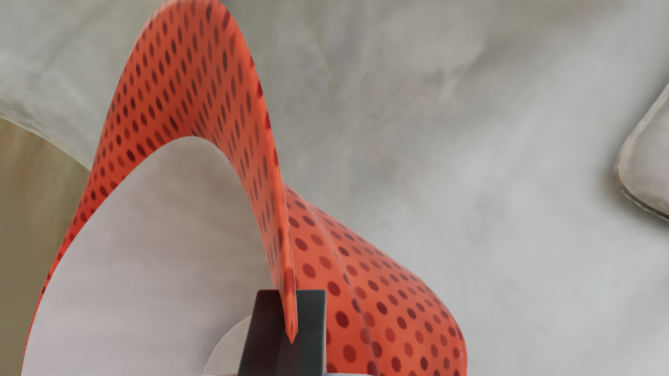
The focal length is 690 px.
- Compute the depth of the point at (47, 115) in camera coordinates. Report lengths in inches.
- Looks like 19.8 inches.
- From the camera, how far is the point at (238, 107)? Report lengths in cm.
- Its depth is about 14.7 centimetres.
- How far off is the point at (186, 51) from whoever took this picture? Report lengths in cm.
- Somewhere near 18.8 centimetres.
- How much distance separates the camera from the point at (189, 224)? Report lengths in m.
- The point at (189, 224) sits about 0.279 metres away.
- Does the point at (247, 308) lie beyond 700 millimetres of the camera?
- no
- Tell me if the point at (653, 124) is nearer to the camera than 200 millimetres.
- no
